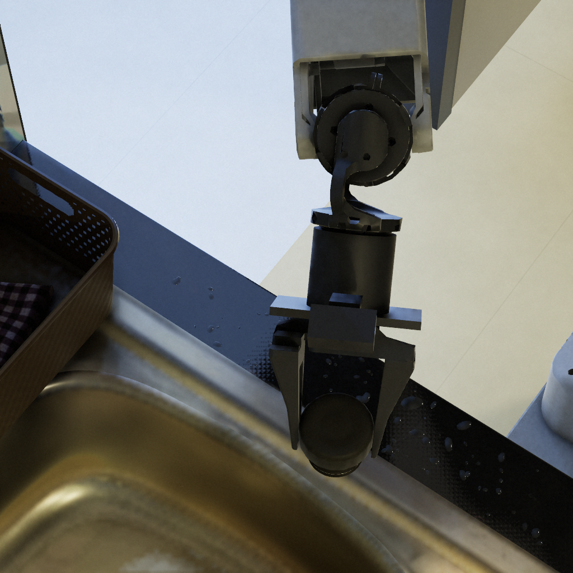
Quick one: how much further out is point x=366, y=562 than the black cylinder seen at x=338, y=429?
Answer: 0.19 m.
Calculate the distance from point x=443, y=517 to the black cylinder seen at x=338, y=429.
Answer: 0.21 m.
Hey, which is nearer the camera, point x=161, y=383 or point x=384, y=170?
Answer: Point x=384, y=170.
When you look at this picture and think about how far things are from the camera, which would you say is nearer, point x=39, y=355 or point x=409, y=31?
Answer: Point x=409, y=31.
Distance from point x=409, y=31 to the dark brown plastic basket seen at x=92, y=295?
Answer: 0.37 m.
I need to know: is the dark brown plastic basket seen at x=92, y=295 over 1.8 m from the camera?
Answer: No.
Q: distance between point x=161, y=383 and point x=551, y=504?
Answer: 0.33 m.
